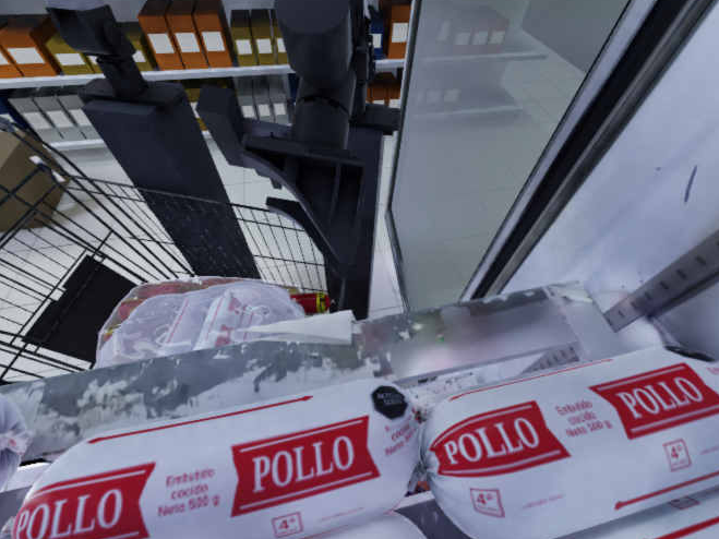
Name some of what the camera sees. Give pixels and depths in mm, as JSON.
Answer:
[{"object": "white sausage", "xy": [80, 518], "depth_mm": 123}]

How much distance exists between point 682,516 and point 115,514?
0.798 ft

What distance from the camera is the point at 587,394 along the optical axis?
0.15m

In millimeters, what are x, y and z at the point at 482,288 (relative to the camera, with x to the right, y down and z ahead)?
(188, 29, 469)

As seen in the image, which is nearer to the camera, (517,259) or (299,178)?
(299,178)

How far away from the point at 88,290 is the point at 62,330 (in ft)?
0.35

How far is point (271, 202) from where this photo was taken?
34.4 centimetres

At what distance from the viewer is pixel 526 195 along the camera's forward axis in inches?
13.63

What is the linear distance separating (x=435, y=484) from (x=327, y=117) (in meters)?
0.29

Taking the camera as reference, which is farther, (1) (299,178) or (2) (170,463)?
(1) (299,178)

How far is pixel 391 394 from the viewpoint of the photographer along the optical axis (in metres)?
0.16

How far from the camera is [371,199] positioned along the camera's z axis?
2.317ft

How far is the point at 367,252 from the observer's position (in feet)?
2.82

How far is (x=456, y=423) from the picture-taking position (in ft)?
0.48

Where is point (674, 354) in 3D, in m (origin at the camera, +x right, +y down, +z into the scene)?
(0.179, 0.048, 0.173)

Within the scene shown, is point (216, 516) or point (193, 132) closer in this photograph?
point (216, 516)

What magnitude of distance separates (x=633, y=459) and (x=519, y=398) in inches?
1.95

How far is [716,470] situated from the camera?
0.14 m
